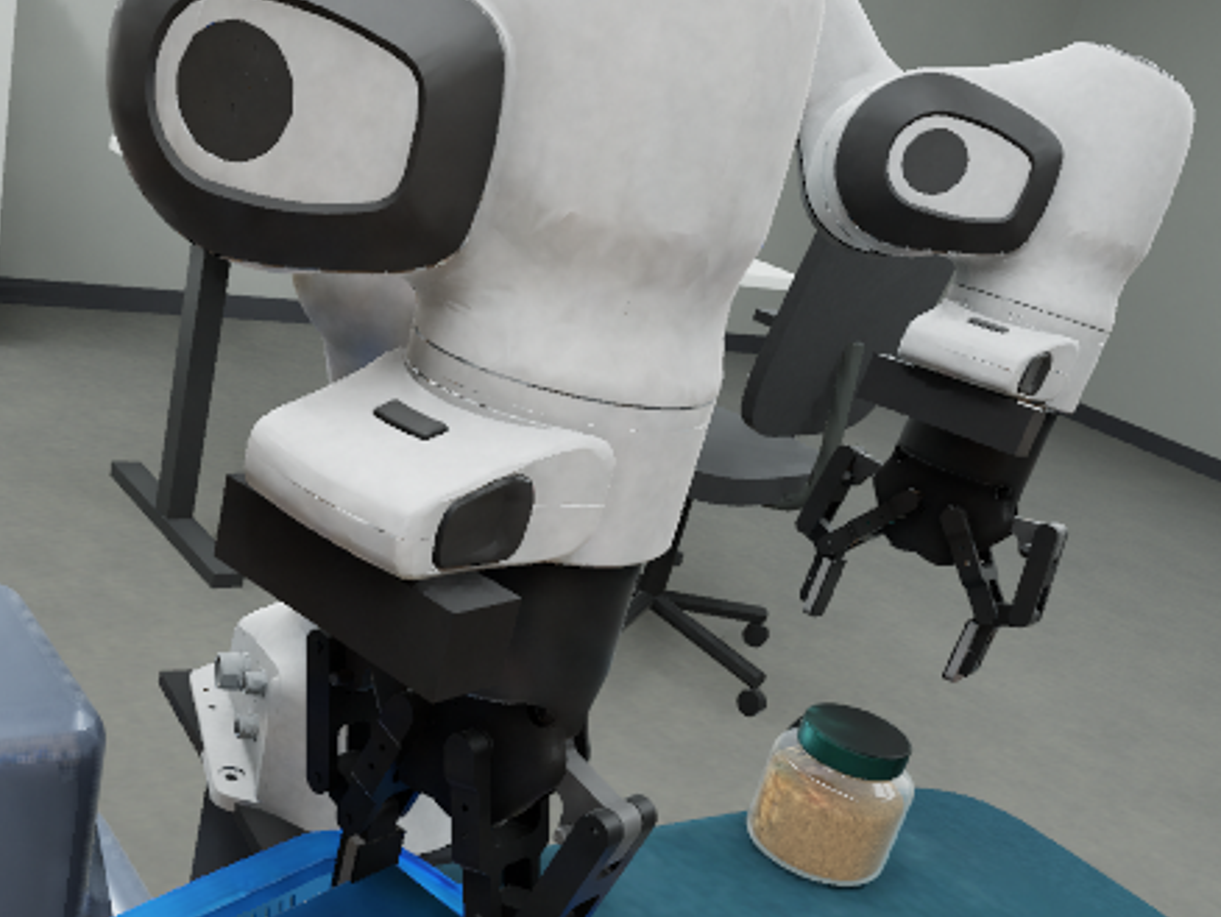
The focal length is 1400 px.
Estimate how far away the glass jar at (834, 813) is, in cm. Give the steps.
True size ≈ 9.0 cm
Endpoints: (761, 776), (894, 843)
Apparent size = √((894 − 761)² + (843 − 776)²) = 149 px
Distance from the camera = focal length × true size / apparent size = 1400 × 9.0 / 149 = 84.6 cm
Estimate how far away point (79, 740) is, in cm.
81.4
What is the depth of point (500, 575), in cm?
38.4
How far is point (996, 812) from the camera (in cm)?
101.1
